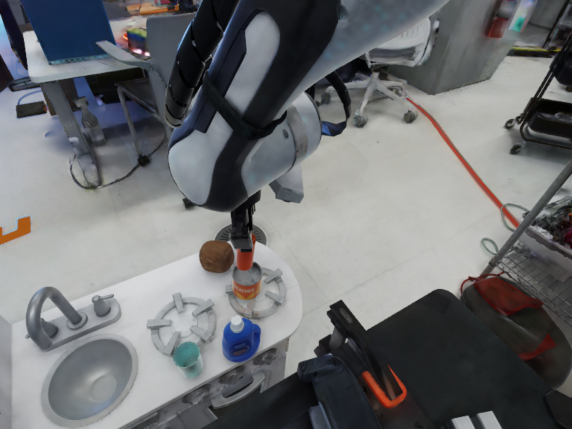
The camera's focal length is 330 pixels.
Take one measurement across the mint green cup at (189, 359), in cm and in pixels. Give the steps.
Real span ~ 4.5 cm
Edge pixels: (175, 363), (201, 357)
Span in the image = sqrt((201 - 175)**2 + (363 - 357)**2) = 27 px
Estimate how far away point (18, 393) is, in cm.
59.4
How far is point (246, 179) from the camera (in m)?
0.316
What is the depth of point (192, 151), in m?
0.293
